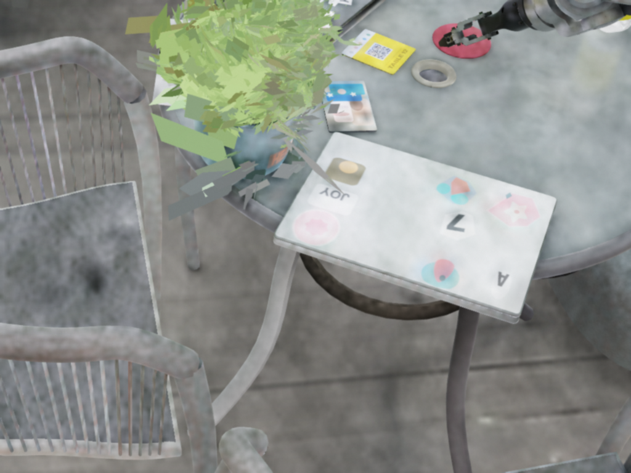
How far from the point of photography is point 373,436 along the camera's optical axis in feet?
6.740

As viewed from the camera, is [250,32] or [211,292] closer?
[250,32]

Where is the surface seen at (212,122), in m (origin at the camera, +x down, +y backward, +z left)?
(-0.134, -1.269, 0.121)

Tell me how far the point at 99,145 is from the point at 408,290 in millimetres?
822

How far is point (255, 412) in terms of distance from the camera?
2.069 m

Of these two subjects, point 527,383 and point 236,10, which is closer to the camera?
point 236,10

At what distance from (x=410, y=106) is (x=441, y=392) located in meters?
0.762

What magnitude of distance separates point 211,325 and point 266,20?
1.045m

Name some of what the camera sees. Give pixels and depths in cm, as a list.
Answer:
- yellow card (390, 50): 166.7 cm
- green potted plant (266, 82): 127.8 cm
- white laptop (393, 214): 138.7 cm
- chair (60, 266): 172.2 cm

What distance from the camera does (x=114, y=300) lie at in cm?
168.3

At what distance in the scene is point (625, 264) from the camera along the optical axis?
81.22 inches

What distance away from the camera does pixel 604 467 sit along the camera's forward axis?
5.067 feet

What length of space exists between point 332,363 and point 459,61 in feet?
2.463

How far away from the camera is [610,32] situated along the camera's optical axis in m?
1.758

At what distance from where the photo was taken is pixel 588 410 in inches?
84.42

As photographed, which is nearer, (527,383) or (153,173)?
(153,173)

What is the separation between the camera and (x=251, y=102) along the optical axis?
127.9 cm

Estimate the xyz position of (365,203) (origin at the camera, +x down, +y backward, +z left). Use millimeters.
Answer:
(-43, -1398, -65)
